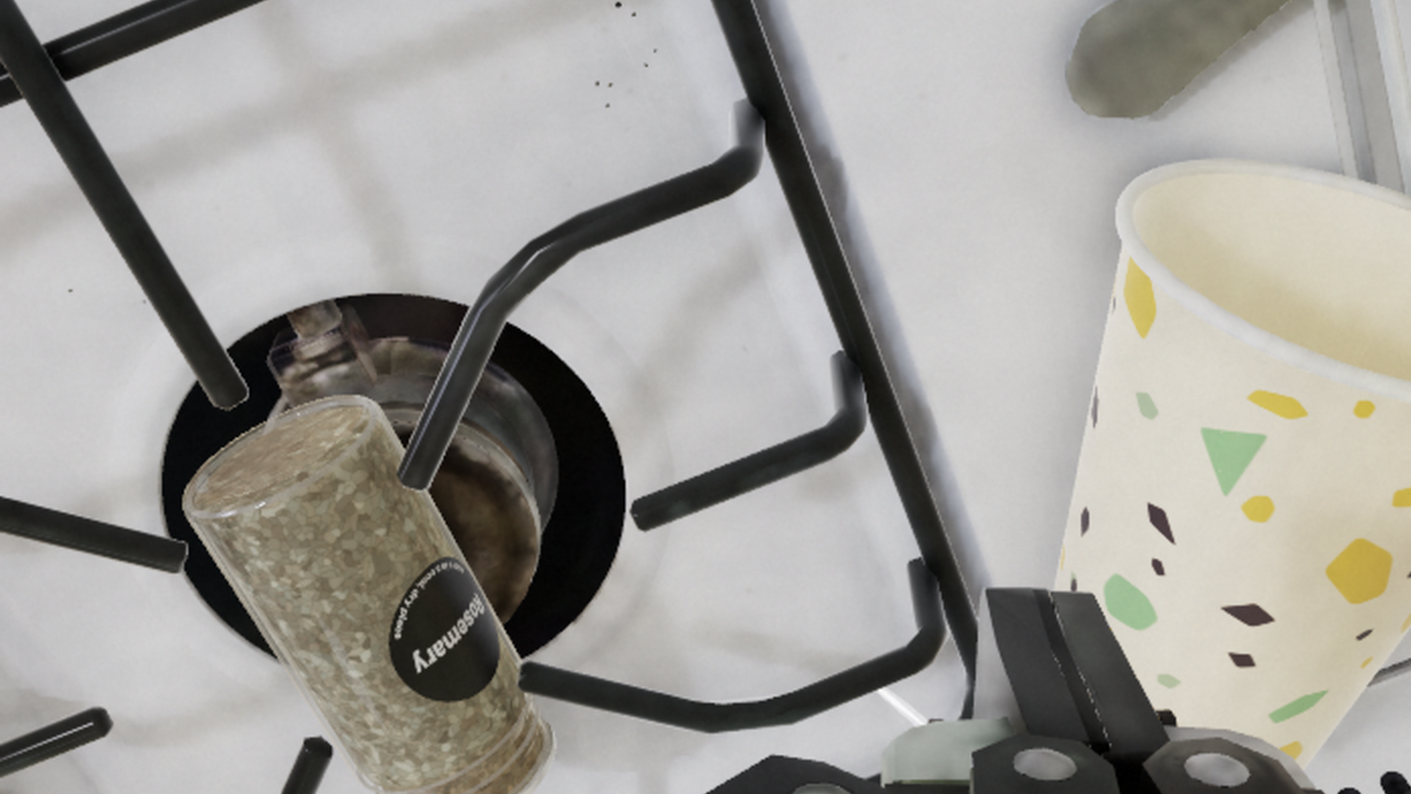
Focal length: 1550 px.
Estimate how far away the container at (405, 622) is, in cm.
30.1
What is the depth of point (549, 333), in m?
0.337
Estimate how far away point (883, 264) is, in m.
0.316
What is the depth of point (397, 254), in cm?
32.5
